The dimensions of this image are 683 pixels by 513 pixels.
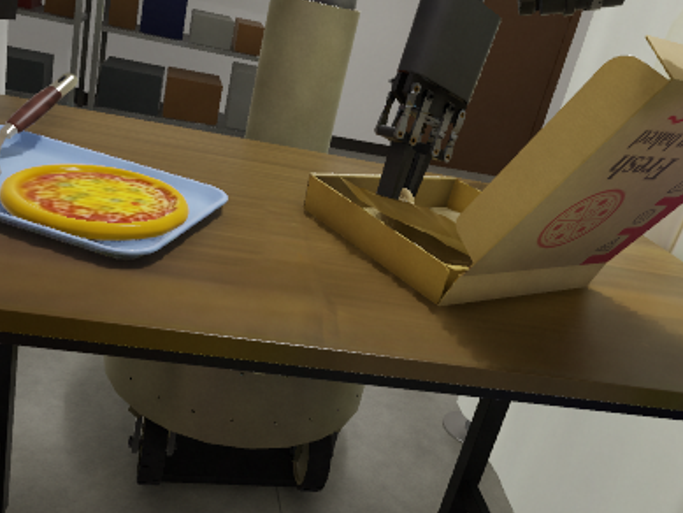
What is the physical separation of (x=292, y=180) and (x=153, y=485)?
0.78m

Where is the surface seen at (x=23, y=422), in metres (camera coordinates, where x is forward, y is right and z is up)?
(1.401, -0.676, -0.353)

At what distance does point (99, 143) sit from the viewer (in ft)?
2.75

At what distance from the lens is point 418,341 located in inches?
21.66

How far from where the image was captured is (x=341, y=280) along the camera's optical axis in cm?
62.6

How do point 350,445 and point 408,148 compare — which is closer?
point 408,148

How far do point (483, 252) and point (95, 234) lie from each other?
13.20 inches

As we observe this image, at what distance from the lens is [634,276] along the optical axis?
0.84 meters

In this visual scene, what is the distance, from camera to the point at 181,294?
0.53 meters

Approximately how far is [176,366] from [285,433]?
236 mm

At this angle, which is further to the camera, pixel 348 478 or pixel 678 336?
pixel 348 478

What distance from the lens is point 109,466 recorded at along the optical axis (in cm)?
134.9

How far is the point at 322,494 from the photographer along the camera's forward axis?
1425 millimetres

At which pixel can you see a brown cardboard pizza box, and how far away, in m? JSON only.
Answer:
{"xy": [559, 185], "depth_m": 0.518}

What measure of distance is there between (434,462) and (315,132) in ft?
2.90

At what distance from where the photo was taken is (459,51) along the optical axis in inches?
26.34

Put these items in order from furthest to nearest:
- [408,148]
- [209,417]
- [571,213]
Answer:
[209,417], [408,148], [571,213]

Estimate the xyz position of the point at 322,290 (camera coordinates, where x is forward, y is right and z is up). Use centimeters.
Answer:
(59.5, -1.8, -3.0)

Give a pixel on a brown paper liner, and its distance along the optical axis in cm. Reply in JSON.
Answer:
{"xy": [446, 222], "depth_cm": 64.9}
